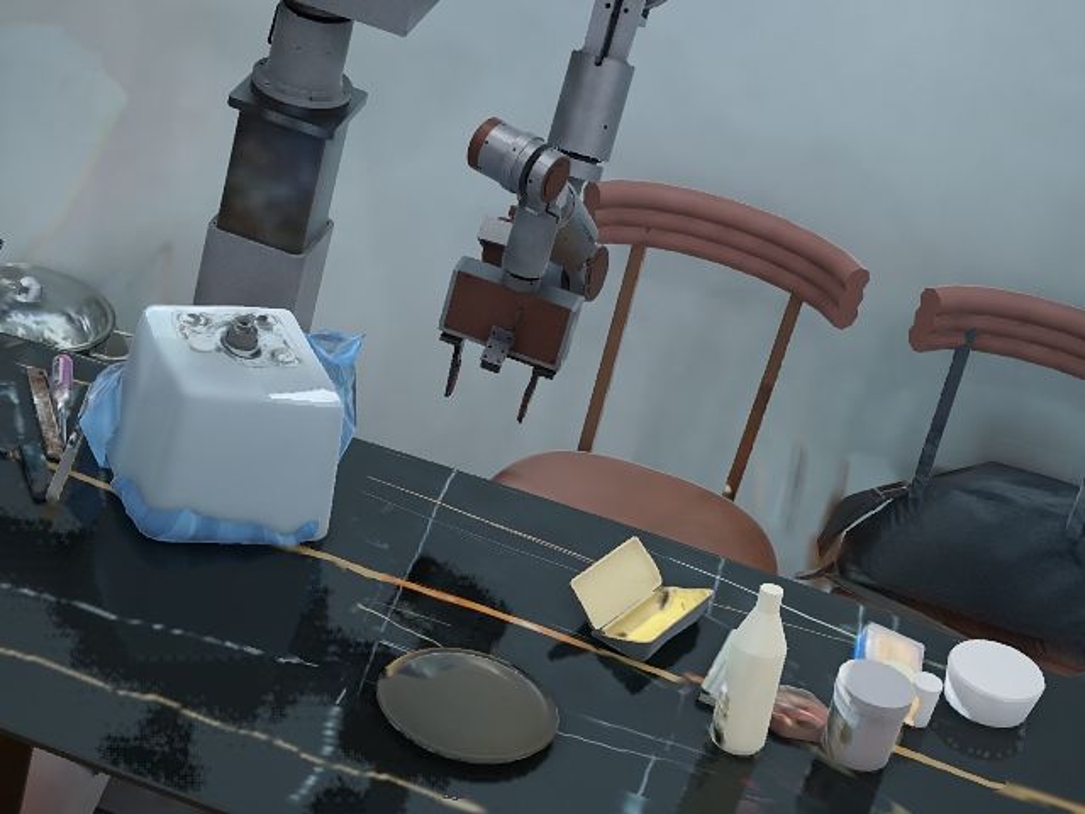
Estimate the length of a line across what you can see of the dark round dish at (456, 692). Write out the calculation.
Actual size ≈ 20.8 cm
Edge pixels: (376, 683), (557, 728)
Size in the image = √((557 - 376)² + (728 - 683)²) = 187 px
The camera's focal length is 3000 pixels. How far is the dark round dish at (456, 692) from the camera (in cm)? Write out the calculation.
Distance from the camera = focal length · actual size / size in the image = 3000 · 20.8 / 187 = 333.7 cm
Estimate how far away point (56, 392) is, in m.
3.694
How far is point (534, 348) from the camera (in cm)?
349.6
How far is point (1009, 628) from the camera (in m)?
4.289
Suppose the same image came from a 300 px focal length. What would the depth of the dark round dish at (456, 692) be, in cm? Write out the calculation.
Distance from the camera = focal length · actual size / size in the image = 300 · 20.8 / 187 = 33.4 cm
